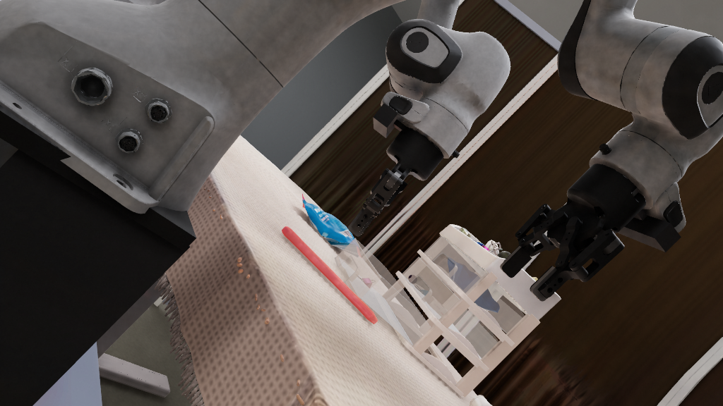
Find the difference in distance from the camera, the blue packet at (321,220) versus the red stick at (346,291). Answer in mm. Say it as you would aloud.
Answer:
three hundred forty-three millimetres
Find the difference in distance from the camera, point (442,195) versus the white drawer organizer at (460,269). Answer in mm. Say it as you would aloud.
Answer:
nine hundred eighteen millimetres
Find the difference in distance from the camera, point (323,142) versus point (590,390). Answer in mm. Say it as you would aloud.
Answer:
six hundred three millimetres
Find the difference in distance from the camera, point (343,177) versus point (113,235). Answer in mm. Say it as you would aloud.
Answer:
one thousand four hundred ninety-five millimetres
